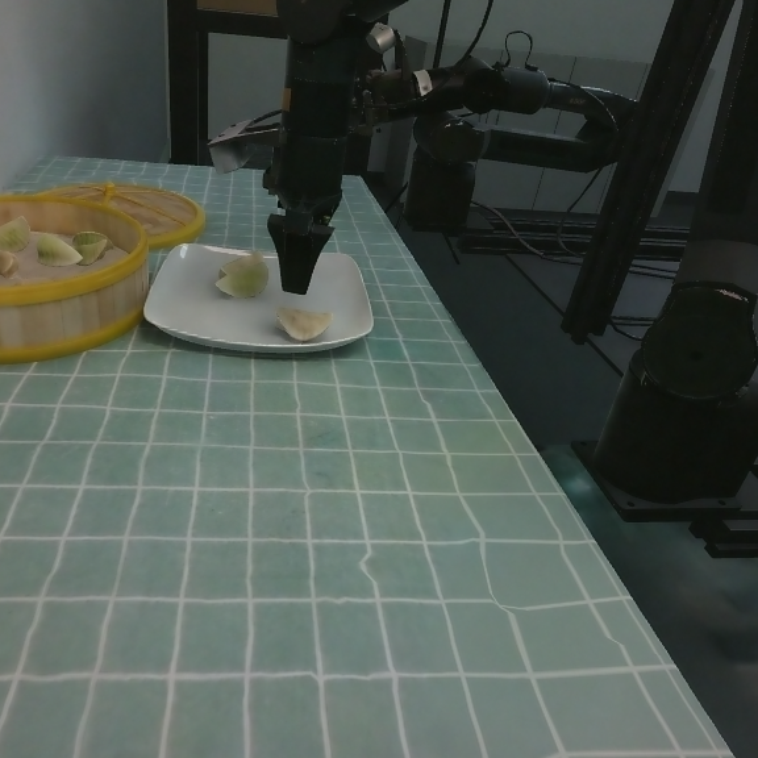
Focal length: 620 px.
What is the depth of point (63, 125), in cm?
132.3
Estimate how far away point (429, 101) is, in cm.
84.8
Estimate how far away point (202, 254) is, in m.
0.768
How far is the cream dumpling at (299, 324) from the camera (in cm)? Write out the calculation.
Physical size ≈ 5.5 cm
Edge pixels: (275, 322), (327, 327)
Apparent size = √((327 - 275)² + (327 - 322)²) = 52 px
Depth = focal length × physical size / apparent size = 620 × 5.5 / 52 = 65.6 cm
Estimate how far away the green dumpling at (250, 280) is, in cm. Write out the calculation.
Physical size ≈ 5.4 cm
Edge pixels: (225, 292), (269, 273)
Apparent size = √((269 - 225)² + (292 - 273)²) = 48 px
Depth = focal length × physical size / apparent size = 620 × 5.4 / 48 = 69.8 cm
